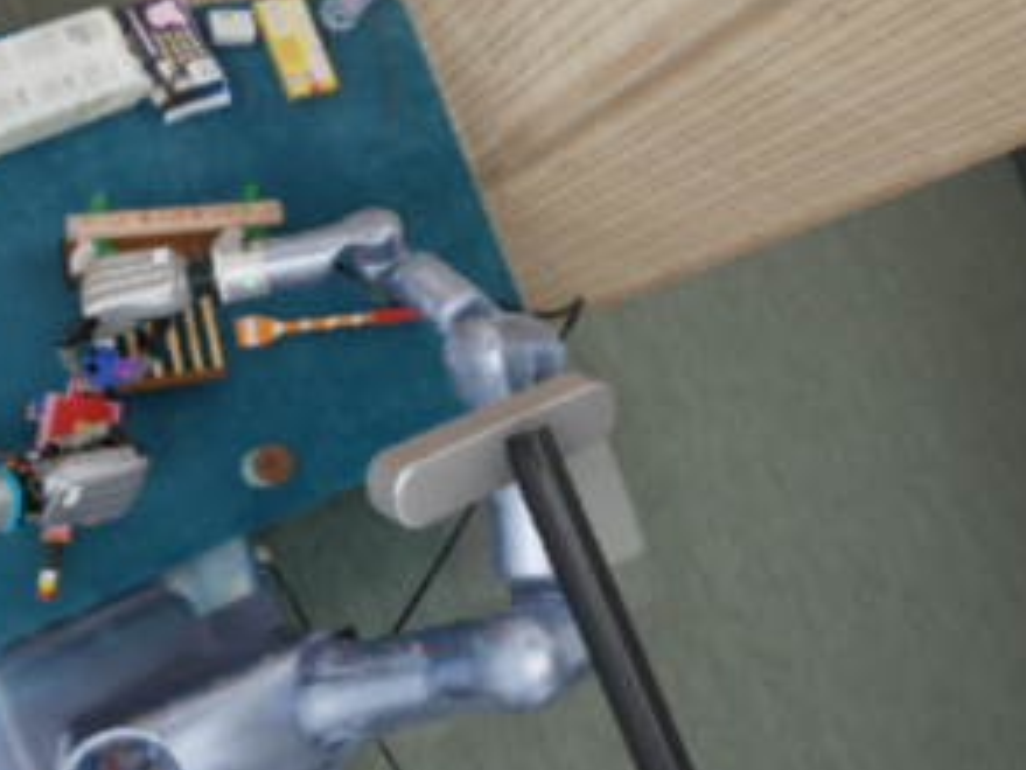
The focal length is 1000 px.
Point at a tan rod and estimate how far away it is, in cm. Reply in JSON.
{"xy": [117, 222], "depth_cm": 109.7}
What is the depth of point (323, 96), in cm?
149.9
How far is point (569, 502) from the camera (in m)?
0.413
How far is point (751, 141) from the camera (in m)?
1.428
